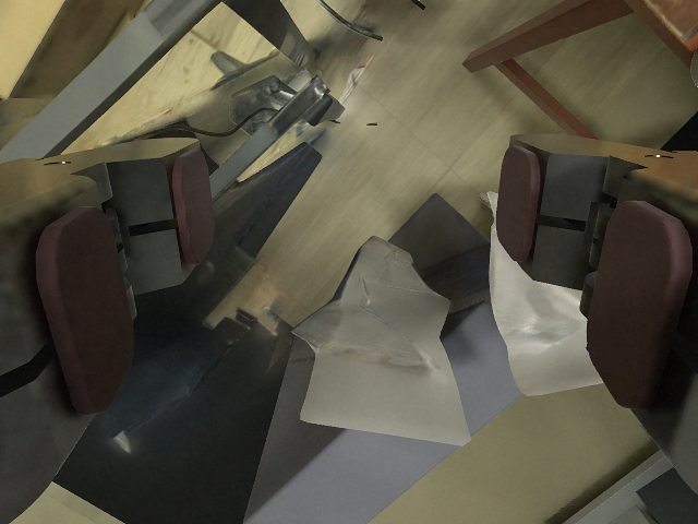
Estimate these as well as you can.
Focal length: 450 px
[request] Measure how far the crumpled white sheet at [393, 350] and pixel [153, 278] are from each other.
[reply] around 42.7 centimeters
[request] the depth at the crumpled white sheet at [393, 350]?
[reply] around 51.7 centimeters
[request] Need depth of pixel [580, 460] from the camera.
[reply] around 135.7 centimeters
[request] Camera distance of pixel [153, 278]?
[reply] around 11.4 centimeters
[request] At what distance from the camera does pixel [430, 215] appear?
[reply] around 99.8 centimeters
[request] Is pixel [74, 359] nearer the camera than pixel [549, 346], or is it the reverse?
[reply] pixel [74, 359]
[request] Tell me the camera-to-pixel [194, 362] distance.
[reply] around 126.4 centimeters
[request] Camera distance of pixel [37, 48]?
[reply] around 80.7 centimeters
